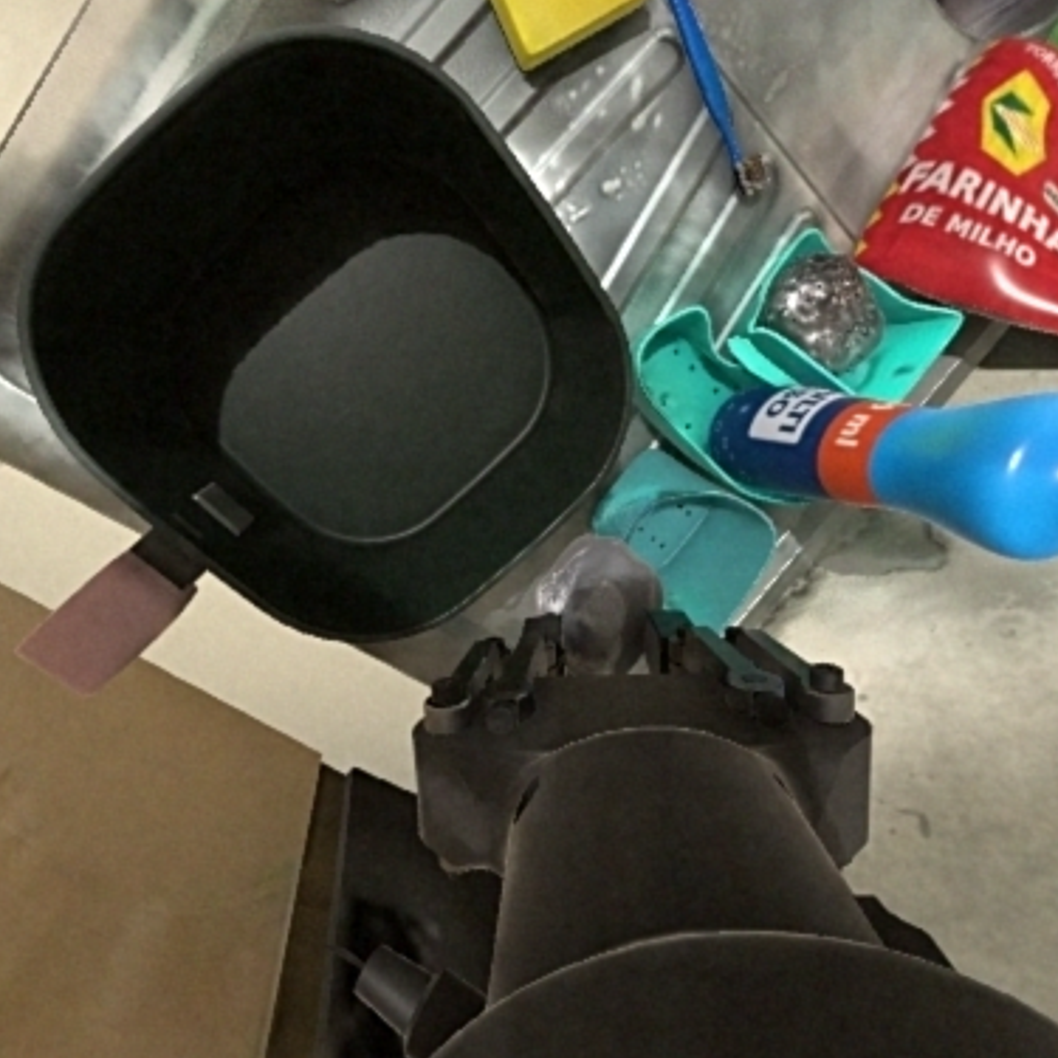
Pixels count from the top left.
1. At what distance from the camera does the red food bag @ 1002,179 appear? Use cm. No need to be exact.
34 centimeters.
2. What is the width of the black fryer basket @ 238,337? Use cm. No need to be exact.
24 centimeters.
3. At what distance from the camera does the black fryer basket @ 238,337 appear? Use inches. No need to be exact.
13 inches.
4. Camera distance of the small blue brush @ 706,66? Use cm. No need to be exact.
34 centimeters.
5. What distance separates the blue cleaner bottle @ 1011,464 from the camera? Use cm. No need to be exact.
20 centimeters.
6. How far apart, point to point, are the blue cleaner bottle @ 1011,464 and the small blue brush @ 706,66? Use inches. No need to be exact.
12 inches.
